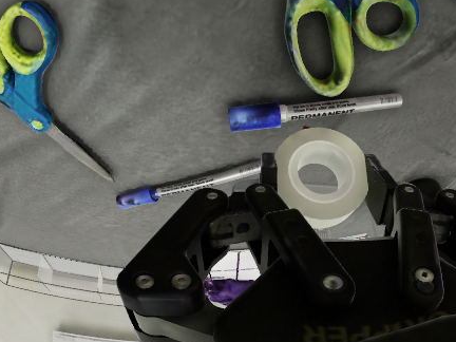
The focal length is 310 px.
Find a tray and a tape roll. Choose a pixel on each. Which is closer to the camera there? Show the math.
Tray: at (102, 286), depth ≈ 43.8 cm
Tape roll: at (327, 212), depth ≈ 14.6 cm
Compare the depths: 14.6 < 43.8
Answer: tape roll
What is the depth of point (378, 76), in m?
0.214
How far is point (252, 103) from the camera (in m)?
0.222
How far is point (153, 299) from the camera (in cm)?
6.7
